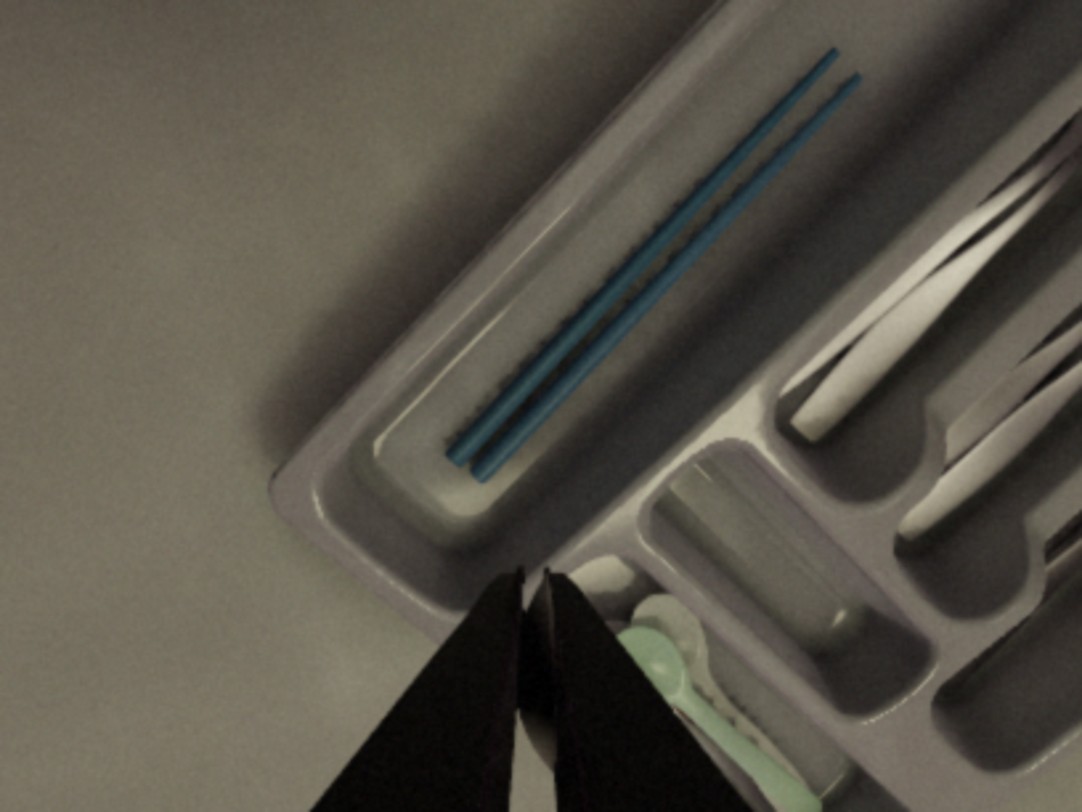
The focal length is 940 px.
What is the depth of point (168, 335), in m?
0.30
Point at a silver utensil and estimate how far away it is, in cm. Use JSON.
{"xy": [818, 409], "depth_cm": 33.8}
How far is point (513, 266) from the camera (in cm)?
26.5
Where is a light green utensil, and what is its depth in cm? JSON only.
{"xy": [664, 662], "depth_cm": 35.1}
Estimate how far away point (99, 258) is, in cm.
29.3
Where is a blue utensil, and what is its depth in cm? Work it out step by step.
Pixel: (523, 423)
Edges: (474, 478), (861, 74)
Apparent size = √((861 - 474)² + (478 - 74)²) = 559 px
True size ≈ 18.1 cm
Distance from the camera = focal length · true size / apparent size = 940 · 18.1 / 559 = 30.4 cm
